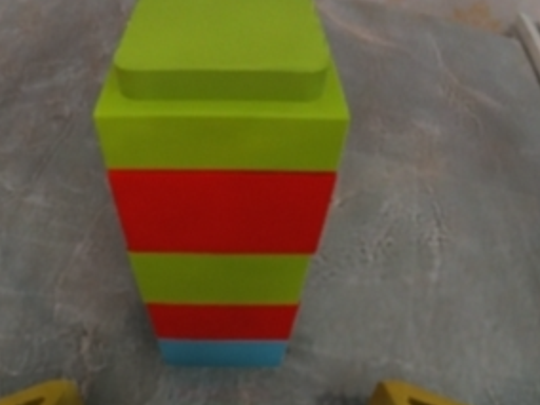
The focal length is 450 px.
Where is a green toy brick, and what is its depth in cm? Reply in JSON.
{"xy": [250, 272], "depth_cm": 8.0}
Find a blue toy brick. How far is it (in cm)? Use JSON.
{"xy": [212, 352], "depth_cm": 11.0}
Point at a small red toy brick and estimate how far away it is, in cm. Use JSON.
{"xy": [225, 227], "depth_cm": 6.9}
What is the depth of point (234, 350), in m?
0.109
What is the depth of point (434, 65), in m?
0.222
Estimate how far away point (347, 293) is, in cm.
13.4
